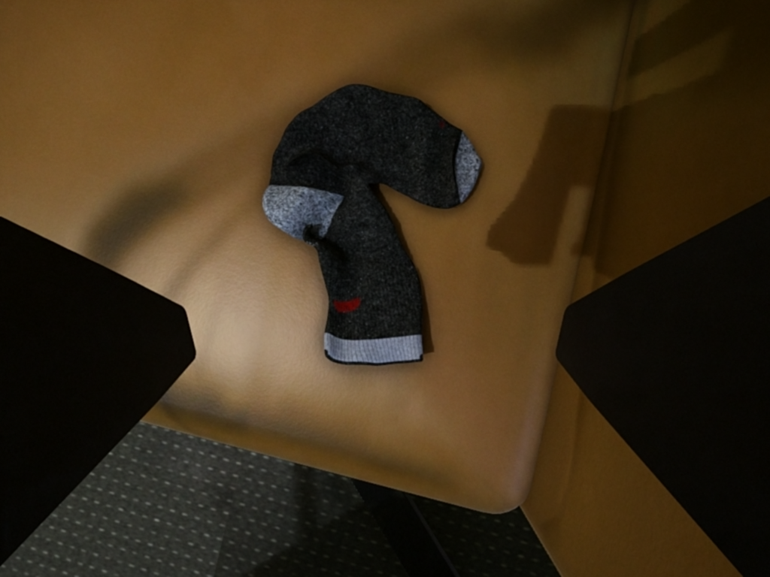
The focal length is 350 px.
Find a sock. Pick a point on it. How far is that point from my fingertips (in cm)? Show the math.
Where the fingertips would meet: at (375, 330), depth: about 7.1 cm
Sock: at (334, 153), depth: about 24.7 cm
Ahead = object depth - fingertip depth = 24.7 - 7.1 = 17.6 cm
Right of the fingertips: about -3.4 cm
Down from the fingertips: about -10.3 cm
Straight-line distance = sqrt(ahead^2 + right^2 + down^2) = sqrt(17.6^2 + (-3.4)^2 + (-10.3)^2) = 20.7 cm
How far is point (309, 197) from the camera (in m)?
0.246
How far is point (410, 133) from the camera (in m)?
0.251
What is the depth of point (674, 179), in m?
0.191
